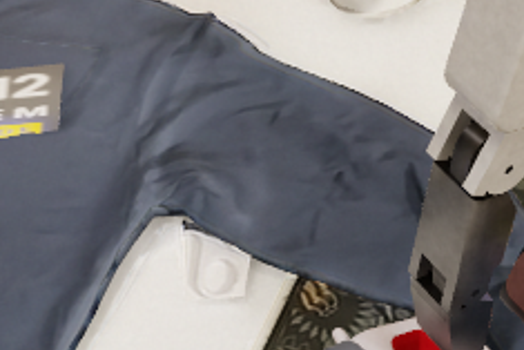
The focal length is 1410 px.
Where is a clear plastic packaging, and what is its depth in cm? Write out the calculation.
Location: (206, 257)
Endpoints: (183, 261), (249, 258)
Size in pixels = sqrt((249 - 183)^2 + (261 - 258)^2) = 66 px
Actual size ≈ 4.4 cm
Distance from the camera = focal length * actual size / size in pixels = 1410 * 4.4 / 66 = 94.0 cm
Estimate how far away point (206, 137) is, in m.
1.000
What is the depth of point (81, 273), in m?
0.905
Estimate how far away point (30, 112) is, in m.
1.034
